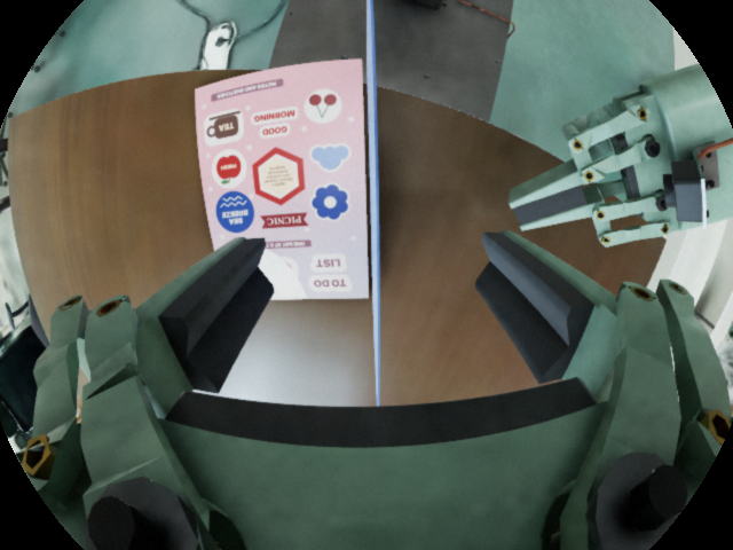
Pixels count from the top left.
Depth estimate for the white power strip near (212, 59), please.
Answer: 67.5 centimeters.
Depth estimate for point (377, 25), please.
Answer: 42.8 centimeters.
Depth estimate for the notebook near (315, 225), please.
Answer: 23.0 centimeters.
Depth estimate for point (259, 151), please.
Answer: 20.1 centimeters.
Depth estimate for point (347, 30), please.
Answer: 43.4 centimeters.
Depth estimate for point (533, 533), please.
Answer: 1.1 centimeters.
